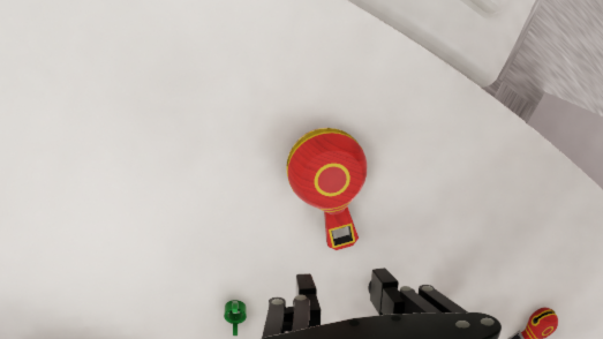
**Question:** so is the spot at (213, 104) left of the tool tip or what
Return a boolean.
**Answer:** True

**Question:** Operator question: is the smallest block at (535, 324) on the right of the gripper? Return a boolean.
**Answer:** True

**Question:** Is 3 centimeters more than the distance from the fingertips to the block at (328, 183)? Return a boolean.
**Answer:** False

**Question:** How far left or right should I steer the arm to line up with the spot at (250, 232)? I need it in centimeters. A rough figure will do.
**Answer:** 4 centimeters to the left

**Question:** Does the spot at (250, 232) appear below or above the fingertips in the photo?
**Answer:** Above

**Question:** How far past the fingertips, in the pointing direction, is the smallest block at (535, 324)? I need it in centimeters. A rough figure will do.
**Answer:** Approx. 12 centimeters

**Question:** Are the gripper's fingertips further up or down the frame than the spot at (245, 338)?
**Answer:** Up

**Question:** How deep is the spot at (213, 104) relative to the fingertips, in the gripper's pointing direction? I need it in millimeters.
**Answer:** Approx. 74 millimeters

